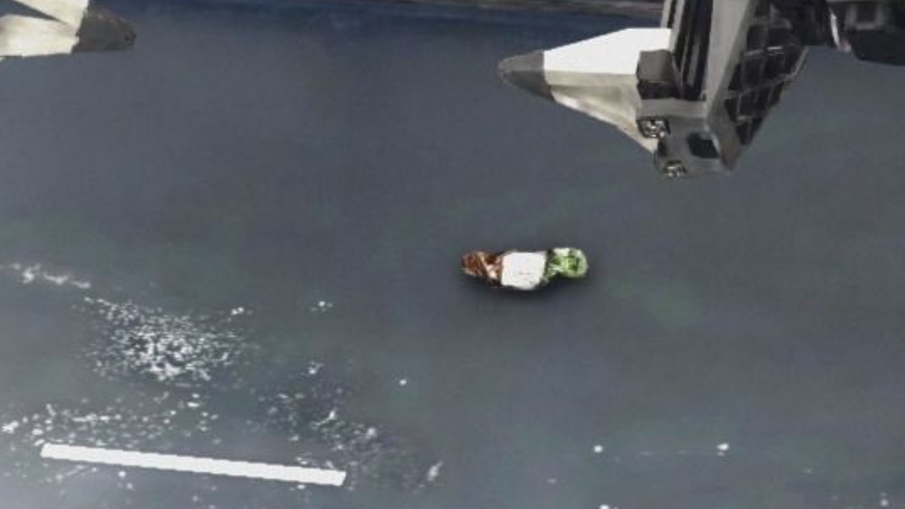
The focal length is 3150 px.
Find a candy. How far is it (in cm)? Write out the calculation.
Position in the image: (524, 270)
Endpoints: (465, 272), (587, 266)
Apparent span = √((587 − 465)² + (272 − 266)²) = 122 px
True span ≈ 6.3 cm
Depth = focal length × true span ÷ apparent span = 3150 × 6.3 ÷ 122 = 162.7 cm
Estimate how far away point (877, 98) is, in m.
1.731
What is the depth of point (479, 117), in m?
1.732
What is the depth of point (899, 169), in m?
1.676
